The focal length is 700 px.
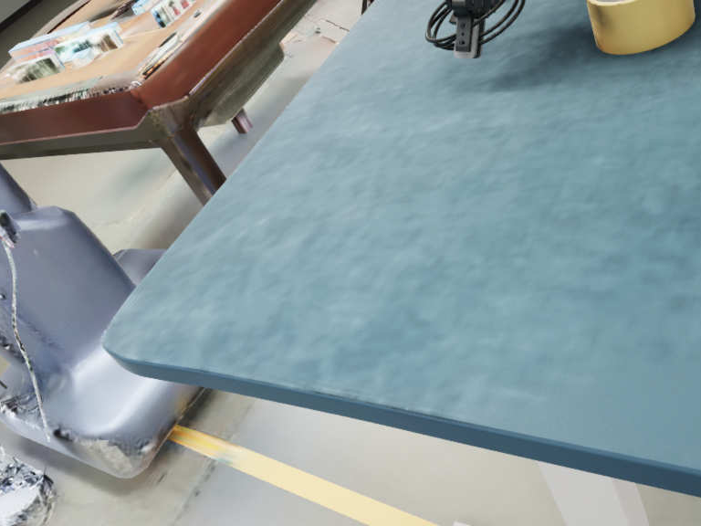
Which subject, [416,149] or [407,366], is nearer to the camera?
[407,366]

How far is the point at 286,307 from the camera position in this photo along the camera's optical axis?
1.993 ft

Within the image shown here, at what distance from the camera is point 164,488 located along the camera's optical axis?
5.156 feet

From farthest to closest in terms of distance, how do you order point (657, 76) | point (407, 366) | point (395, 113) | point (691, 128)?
point (395, 113) → point (657, 76) → point (691, 128) → point (407, 366)

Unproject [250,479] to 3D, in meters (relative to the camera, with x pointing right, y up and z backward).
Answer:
(-0.213, -0.462, -1.487)

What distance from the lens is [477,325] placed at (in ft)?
1.645

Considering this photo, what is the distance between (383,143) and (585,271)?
306mm

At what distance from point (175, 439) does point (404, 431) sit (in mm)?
594

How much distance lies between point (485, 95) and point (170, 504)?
1192 millimetres

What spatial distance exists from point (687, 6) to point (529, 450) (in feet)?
1.477

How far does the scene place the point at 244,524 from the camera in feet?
4.622

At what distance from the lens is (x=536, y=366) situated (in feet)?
1.494

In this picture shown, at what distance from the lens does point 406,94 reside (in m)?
0.802

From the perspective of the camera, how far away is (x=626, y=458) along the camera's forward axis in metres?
0.389

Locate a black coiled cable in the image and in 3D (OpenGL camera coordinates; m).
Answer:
[435, 42], at (0.088, 0.227, -0.732)

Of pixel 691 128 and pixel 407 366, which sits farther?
pixel 691 128

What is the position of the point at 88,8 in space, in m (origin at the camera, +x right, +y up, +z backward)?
(-0.814, 0.792, -2.144)

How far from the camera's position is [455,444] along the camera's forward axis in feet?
4.422
